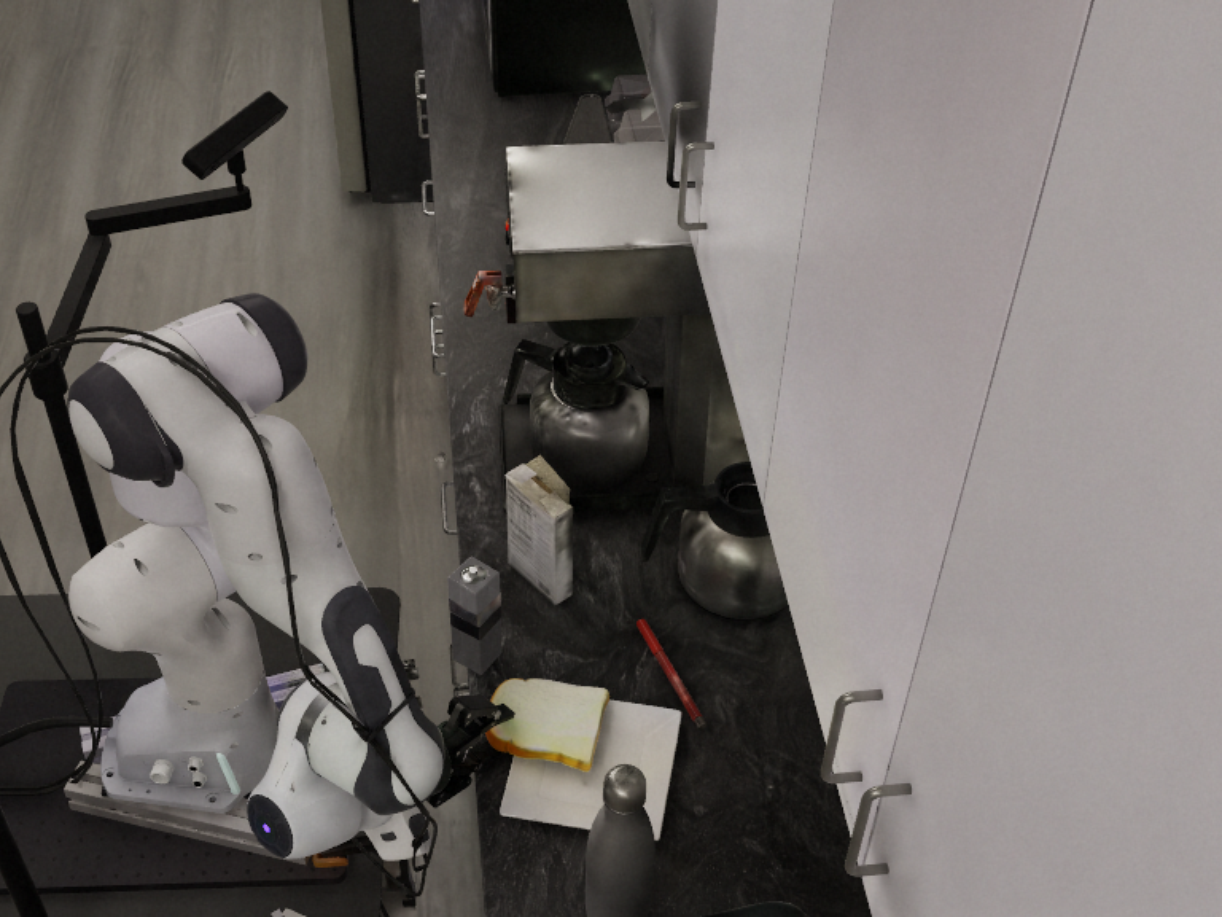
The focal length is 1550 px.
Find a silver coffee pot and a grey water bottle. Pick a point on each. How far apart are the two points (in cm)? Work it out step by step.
Silver coffee pot: pixel (608, 433), depth ≈ 205.7 cm
Grey water bottle: pixel (621, 871), depth ≈ 154.6 cm
Offset in the image plane ≈ 44.4 cm
Depth offset = 205.7 − 154.6 = 51.1 cm
Distance = √(offset in the image plane² + depth offset²) = √(44.4² + 51.1²) = 67.7 cm
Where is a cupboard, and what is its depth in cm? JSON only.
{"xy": [937, 220], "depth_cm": 92.4}
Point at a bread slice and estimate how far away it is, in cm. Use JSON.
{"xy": [552, 721], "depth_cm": 180.9}
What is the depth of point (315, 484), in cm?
137.2
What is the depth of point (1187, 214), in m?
0.62
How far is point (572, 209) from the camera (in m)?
1.85
